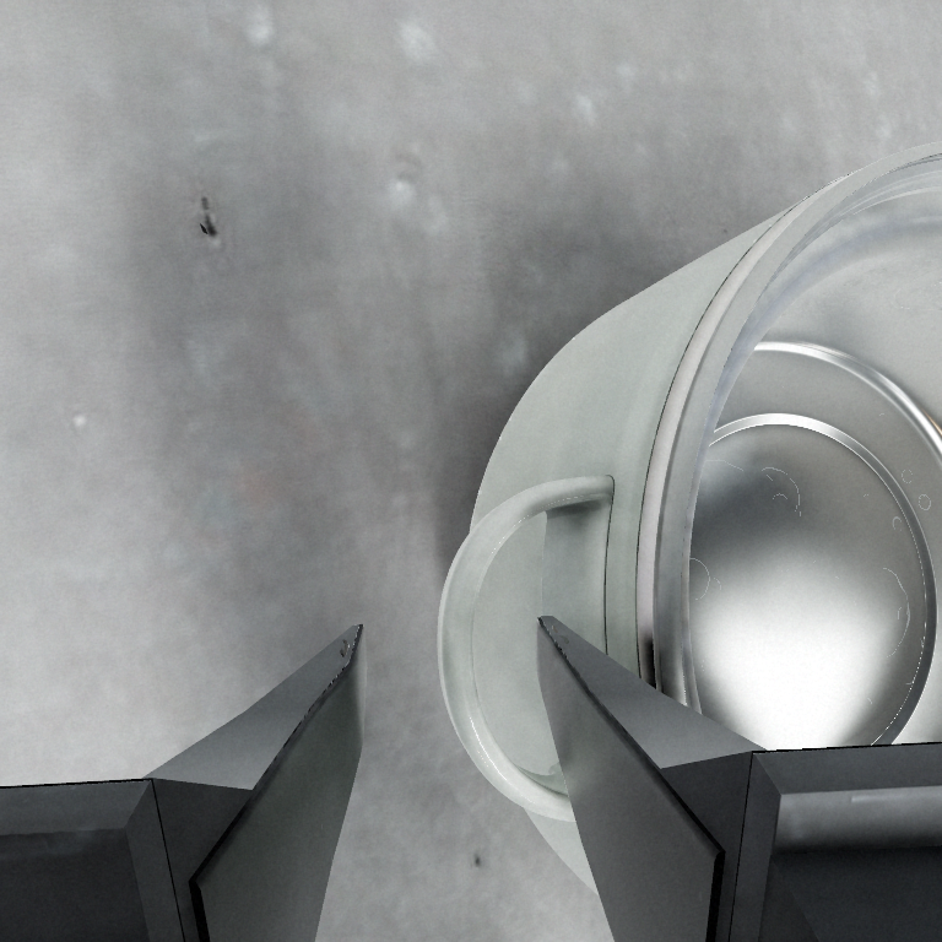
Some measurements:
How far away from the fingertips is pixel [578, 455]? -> 58 millimeters
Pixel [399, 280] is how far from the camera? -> 264 millimeters
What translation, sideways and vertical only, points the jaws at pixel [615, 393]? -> right 41 millimeters and up 45 millimeters
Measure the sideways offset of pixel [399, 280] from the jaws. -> left 17 millimeters
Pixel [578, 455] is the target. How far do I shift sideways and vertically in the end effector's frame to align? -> right 32 millimeters and up 30 millimeters
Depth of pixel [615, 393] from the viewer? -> 161 millimeters
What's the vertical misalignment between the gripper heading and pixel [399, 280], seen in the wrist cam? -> up 70 millimeters
